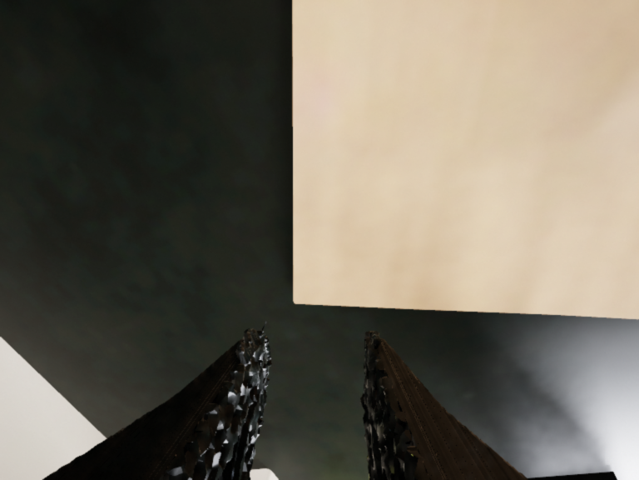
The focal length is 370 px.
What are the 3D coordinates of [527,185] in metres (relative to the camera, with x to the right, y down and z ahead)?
(0.055, -0.014, 0.099)

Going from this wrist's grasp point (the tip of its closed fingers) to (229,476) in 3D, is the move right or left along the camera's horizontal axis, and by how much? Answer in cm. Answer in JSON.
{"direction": "left", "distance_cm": 1.7}

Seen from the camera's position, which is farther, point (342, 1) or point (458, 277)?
point (458, 277)

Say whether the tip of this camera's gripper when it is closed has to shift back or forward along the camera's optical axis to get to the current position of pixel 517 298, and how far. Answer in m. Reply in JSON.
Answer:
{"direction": "forward", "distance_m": 0.019}

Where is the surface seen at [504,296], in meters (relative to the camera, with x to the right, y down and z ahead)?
(0.058, 0.018, 0.117)

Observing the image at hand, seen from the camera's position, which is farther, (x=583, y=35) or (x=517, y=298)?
(x=517, y=298)

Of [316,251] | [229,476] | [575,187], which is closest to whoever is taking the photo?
[229,476]

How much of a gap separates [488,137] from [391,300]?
0.059 metres

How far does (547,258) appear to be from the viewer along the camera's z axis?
0.355 ft

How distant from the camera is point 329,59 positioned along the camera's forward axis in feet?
0.304

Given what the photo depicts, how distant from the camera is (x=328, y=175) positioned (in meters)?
0.108

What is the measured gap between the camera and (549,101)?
0.088 metres

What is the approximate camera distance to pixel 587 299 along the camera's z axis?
112 mm

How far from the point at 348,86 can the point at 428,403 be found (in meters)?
0.075

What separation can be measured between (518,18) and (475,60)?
0.036 ft

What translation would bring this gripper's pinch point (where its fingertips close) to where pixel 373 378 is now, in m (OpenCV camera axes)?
(0.013, 0.001, -0.016)

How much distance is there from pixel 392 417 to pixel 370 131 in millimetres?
69

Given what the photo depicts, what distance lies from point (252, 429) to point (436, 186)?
3.03 inches

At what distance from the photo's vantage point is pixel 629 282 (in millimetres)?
107

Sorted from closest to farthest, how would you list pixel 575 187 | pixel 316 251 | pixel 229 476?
1. pixel 229 476
2. pixel 575 187
3. pixel 316 251

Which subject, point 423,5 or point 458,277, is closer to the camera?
point 423,5

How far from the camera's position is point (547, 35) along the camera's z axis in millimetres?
82

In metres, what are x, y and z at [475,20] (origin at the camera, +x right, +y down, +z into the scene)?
(0.035, -0.049, 0.083)

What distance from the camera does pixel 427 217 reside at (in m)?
0.108

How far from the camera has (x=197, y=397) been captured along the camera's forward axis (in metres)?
0.061

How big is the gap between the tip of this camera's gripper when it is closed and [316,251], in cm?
3.5

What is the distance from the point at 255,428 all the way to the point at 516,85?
0.100 metres
